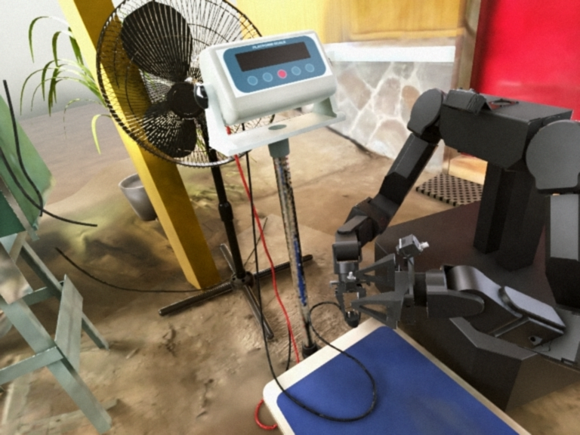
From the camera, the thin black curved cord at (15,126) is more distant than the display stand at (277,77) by 114mm.
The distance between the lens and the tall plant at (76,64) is 1762mm.
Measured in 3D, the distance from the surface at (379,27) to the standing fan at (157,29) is 1683mm.
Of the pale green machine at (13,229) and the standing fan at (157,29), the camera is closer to the pale green machine.
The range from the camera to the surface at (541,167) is 643mm.
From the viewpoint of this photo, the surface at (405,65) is 2041mm away.
